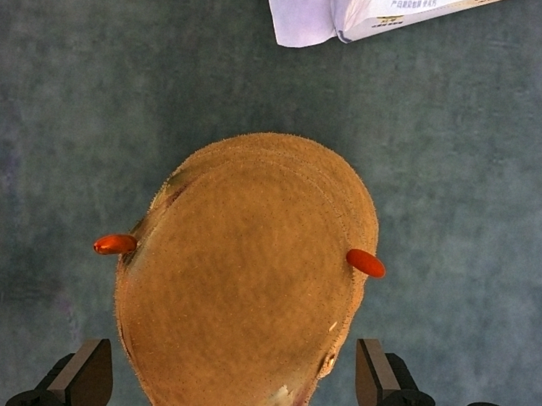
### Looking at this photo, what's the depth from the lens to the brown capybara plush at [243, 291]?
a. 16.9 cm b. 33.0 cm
a

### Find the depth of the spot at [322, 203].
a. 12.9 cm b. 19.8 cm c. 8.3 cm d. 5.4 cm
b

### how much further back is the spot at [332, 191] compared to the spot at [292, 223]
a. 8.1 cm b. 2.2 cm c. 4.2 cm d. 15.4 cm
a

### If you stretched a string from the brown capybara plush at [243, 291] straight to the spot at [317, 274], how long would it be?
2.7 cm

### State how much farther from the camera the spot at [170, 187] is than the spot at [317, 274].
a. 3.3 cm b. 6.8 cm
b

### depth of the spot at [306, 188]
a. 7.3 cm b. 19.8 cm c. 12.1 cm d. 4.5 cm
b

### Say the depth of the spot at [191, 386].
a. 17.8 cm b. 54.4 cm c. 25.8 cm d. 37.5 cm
a

